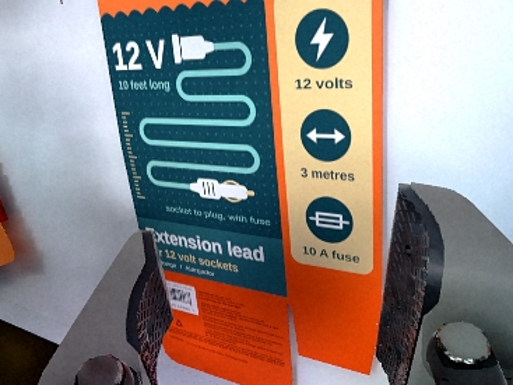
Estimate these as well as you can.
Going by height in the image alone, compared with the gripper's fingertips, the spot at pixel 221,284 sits lower.
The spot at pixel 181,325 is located 20.4 centimetres from the end effector's fingertips.
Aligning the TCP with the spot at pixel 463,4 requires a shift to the right.
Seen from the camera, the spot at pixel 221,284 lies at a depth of 28.5 centimetres.
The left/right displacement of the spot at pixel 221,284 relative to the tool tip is 2.4 centimetres left.
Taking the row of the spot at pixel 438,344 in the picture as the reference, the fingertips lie above it.
